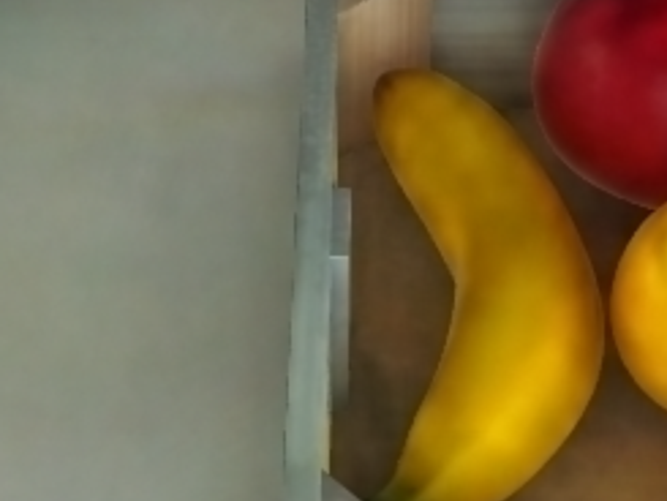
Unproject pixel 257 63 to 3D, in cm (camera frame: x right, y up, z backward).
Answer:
(-2.4, 5.8, -81.2)

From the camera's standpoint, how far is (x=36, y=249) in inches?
28.71

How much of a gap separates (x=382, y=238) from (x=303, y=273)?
0.326ft

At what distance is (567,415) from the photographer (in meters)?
0.626

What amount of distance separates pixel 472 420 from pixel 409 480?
0.021 meters

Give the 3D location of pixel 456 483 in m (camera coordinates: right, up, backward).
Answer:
(0.029, -0.054, -0.607)

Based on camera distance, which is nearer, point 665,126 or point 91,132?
point 665,126

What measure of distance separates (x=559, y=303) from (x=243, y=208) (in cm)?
14.0

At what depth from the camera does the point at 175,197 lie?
75.1 centimetres

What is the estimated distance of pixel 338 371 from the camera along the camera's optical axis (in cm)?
65.3

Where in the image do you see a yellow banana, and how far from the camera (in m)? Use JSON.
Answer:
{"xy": [496, 434], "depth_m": 0.607}

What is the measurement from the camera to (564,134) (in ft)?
2.322

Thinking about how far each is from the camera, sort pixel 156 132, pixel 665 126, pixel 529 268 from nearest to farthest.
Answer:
1. pixel 529 268
2. pixel 665 126
3. pixel 156 132

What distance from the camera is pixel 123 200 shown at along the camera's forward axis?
0.749 m

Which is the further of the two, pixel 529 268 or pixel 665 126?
pixel 665 126

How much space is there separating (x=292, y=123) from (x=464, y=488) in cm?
20.3

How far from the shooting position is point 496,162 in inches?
26.98

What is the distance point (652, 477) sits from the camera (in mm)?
639
